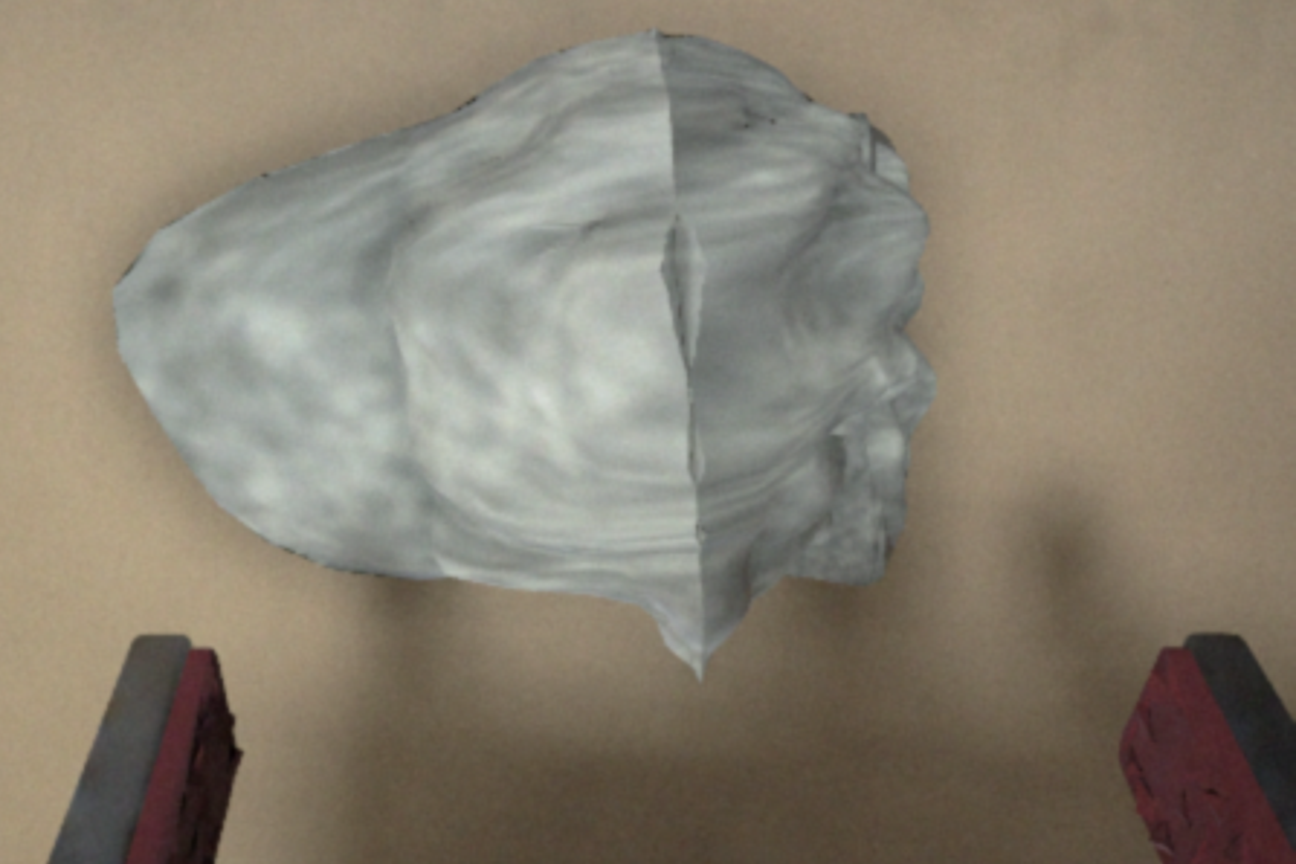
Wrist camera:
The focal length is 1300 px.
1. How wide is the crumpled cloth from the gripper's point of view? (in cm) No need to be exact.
10
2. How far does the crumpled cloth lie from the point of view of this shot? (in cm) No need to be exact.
14
